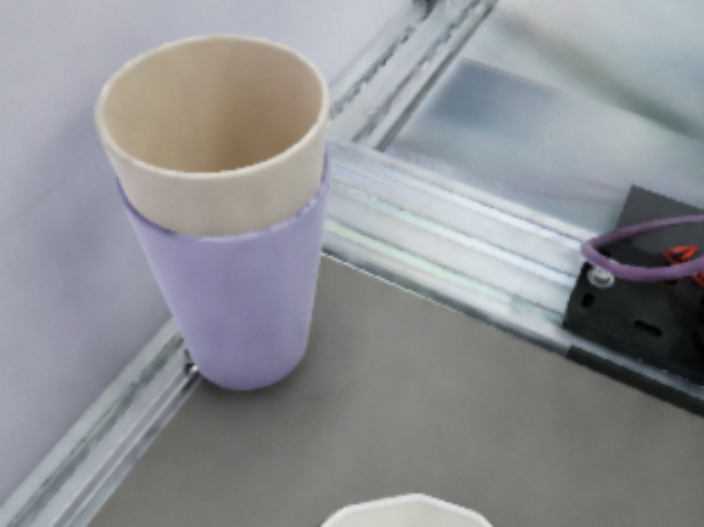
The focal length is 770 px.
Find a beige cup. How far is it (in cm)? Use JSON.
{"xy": [180, 122], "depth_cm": 34.0}
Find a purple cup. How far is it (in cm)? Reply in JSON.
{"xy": [265, 276], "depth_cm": 31.5}
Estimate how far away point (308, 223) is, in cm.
31.0
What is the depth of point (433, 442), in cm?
37.4
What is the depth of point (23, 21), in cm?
29.6
